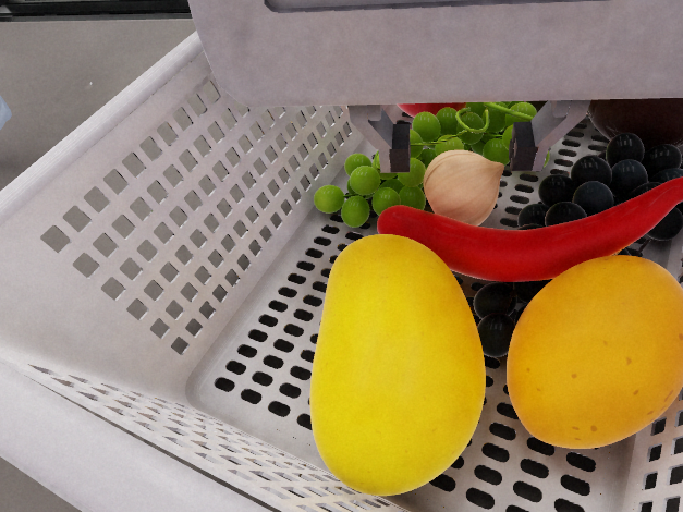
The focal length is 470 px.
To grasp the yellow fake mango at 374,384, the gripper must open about 6.3 cm.
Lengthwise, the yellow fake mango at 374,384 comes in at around 9.8 cm.
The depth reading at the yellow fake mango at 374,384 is 15.2 cm.
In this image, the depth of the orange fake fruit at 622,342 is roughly 14.7 cm.
